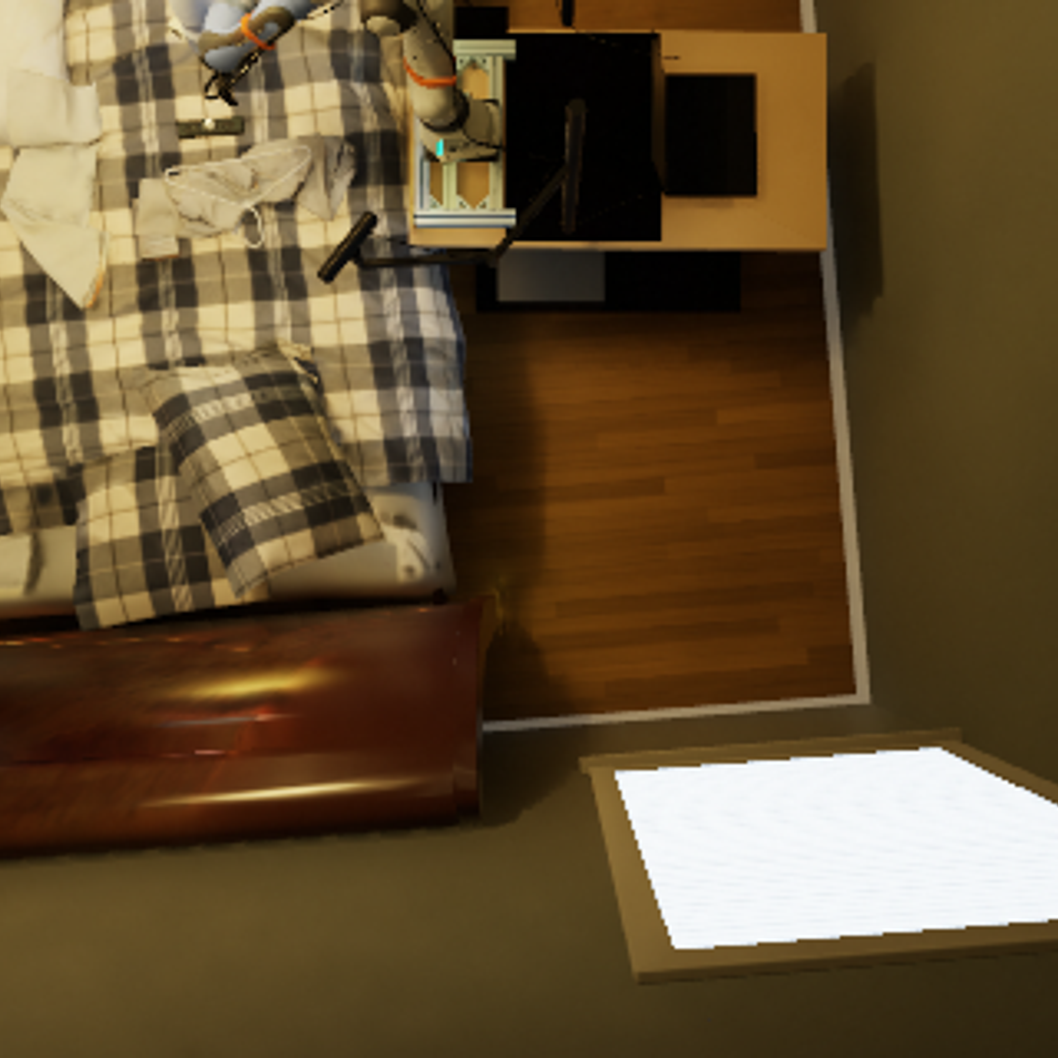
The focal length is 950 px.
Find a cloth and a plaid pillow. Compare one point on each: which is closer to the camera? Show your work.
Cloth: at (67, 127), depth ~ 265.5 cm
Plaid pillow: at (236, 484), depth ~ 239.9 cm
Compare the depths: 239.9 < 265.5
Closer: plaid pillow
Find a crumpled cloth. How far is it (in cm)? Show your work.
Pixel: (243, 183)
Opposite edges: (139, 204), (356, 171)
Size in pixels = sqrt((356 - 139)**2 + (204 - 171)**2) = 219 px
Actual size ~ 60.9 cm
Depth = focal length * actual size / size in pixels = 950 * 60.9 / 219 = 264.2 cm
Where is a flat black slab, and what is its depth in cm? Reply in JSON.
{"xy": [699, 127], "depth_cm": 260.8}
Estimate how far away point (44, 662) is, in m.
2.396
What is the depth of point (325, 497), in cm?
249.4
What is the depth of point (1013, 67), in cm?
201.3
